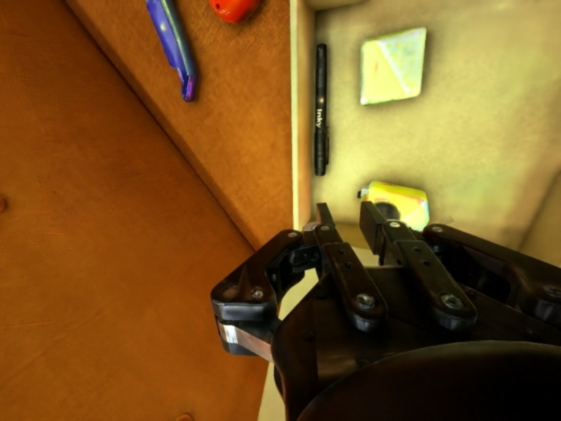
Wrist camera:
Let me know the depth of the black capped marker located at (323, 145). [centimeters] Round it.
Roughly 27 centimeters
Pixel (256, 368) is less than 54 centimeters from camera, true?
Yes
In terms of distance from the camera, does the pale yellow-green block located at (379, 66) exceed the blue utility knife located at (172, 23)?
No
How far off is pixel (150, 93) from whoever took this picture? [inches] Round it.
Roughly 15 inches
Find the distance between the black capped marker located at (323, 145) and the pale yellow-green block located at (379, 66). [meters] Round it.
Roughly 0.09 meters
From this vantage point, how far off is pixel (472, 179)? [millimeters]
Roughly 231 millimeters
